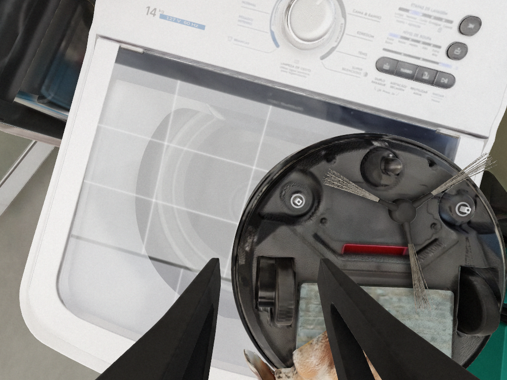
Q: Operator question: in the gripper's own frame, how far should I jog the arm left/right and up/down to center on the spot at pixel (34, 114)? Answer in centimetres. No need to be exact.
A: The in-plane displacement from the gripper axis to the spot at pixel (34, 114) amounts to 32 cm left and 3 cm up.
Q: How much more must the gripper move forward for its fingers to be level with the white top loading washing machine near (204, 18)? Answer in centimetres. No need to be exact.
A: Close to 27 cm.
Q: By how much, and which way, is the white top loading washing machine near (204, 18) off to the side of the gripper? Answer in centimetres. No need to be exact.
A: Maybe 7 cm left.
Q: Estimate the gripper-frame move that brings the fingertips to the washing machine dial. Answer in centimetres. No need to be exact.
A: Roughly 6 cm right, 15 cm up and 23 cm forward.
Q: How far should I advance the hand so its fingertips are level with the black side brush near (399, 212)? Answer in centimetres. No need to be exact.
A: Approx. 11 cm.
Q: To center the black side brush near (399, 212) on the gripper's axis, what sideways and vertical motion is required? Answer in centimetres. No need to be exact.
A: The in-plane displacement from the gripper axis to the black side brush near (399, 212) amounts to 14 cm right and 5 cm down.
